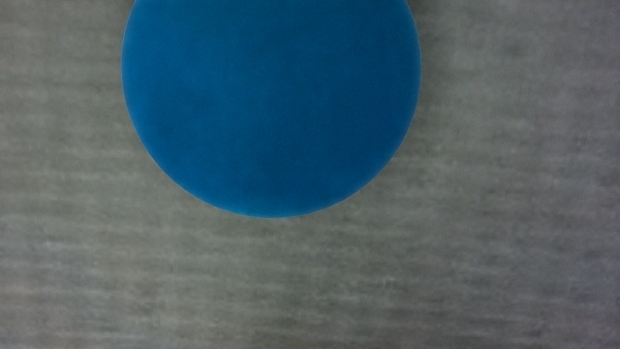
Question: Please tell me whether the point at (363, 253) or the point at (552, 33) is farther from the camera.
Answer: the point at (363, 253)

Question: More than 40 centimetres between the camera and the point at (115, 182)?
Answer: no

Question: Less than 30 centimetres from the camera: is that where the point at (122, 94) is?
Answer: yes

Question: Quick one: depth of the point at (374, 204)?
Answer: That's 19.5 centimetres.

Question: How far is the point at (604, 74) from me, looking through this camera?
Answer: It's roughly 17.9 centimetres from the lens.

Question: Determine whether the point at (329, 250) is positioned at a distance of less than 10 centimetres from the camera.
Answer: no

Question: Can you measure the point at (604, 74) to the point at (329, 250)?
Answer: I'd say 9.2 centimetres.

